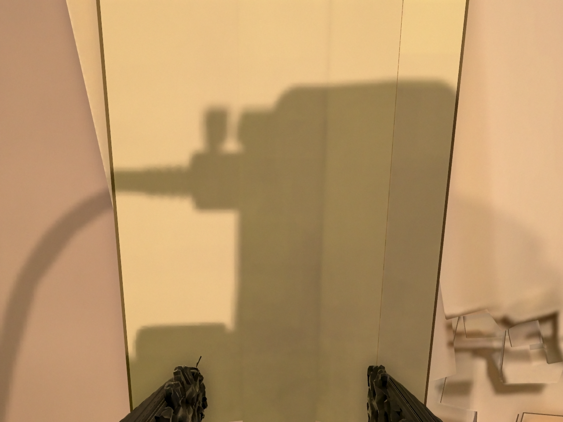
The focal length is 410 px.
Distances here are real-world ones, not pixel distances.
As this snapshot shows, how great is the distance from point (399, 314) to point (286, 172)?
0.149 feet

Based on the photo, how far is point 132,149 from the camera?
9.4cm

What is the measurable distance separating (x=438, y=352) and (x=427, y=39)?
9.1 centimetres

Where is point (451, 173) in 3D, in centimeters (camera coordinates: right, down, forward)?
(4.4, -1.0, 10.6)

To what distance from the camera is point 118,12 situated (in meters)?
0.09

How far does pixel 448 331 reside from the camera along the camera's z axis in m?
0.12

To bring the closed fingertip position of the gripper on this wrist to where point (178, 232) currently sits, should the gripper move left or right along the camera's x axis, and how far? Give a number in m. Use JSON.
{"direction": "left", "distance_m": 0.026}

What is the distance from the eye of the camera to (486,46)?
0.10 metres

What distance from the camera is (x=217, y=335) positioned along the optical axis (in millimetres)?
108

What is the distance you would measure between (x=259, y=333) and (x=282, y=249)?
0.02 meters

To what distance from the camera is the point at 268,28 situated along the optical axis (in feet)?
0.30

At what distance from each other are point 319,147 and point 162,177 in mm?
38

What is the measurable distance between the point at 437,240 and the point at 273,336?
0.05 m

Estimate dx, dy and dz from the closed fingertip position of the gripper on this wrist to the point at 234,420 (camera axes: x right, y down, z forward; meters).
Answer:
(-0.014, 0.017, 0.019)

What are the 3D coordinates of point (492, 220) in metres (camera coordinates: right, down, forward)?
(0.057, 0.002, 0.111)

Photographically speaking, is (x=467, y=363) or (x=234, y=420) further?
(x=467, y=363)

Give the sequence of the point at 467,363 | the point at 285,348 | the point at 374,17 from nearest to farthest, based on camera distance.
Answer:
1. the point at 374,17
2. the point at 285,348
3. the point at 467,363

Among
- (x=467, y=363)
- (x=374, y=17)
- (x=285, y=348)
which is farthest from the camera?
(x=467, y=363)

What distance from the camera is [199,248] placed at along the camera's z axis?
0.10 meters

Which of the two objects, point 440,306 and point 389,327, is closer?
point 389,327

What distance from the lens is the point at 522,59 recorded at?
0.11 m

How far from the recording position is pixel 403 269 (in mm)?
100

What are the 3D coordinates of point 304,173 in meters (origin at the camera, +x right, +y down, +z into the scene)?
(0.005, -0.009, 0.099)

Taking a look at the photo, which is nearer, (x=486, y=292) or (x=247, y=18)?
(x=247, y=18)

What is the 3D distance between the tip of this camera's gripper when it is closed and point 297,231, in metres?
0.04
